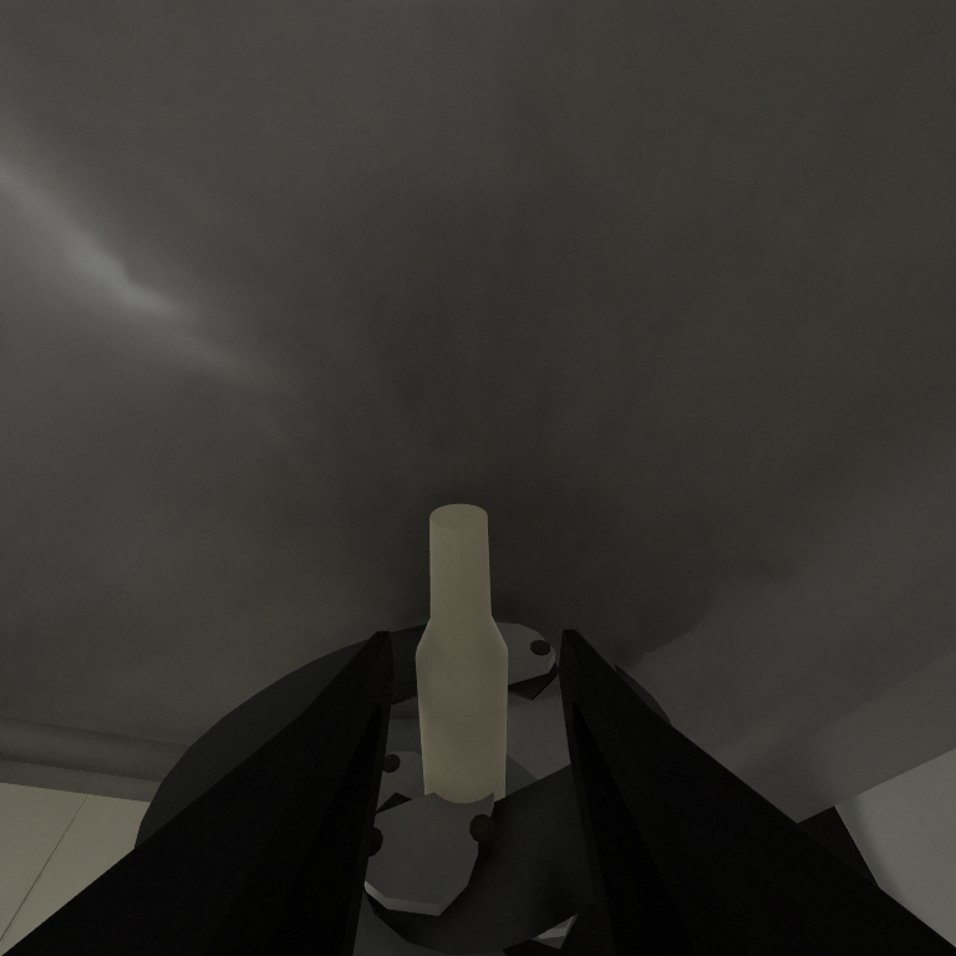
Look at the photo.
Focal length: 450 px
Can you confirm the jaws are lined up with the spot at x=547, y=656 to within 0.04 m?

Yes.

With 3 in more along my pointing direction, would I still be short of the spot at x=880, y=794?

No.

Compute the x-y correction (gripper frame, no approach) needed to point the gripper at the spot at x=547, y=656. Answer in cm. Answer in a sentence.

The in-plane displacement from the gripper axis to the spot at x=547, y=656 amounts to 2.0 cm to the right and 1.8 cm down.

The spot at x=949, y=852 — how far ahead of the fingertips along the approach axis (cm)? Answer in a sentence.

The gripper's remaining advance to be level with the spot at x=949, y=852 is 2.1 cm.

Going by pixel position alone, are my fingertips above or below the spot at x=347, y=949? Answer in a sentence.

In the camera image, the fingertips are above the spot at x=347, y=949.

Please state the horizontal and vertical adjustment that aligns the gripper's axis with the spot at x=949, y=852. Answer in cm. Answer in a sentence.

Aligning the claw with the spot at x=949, y=852 in gripper coordinates takes 19.4 cm to the right and 13.6 cm down.

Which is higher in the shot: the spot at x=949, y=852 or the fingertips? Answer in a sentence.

In the shot, the fingertips appear higher than the spot at x=949, y=852.

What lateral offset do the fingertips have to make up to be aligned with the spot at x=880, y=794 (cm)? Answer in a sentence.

Compared with the fingertips, the spot at x=880, y=794 sits off to the side by 18.9 cm to the right.

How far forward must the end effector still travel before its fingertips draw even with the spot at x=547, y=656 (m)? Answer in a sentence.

The approach-axis offset between the TCP and the spot at x=547, y=656 is 0.014 m.

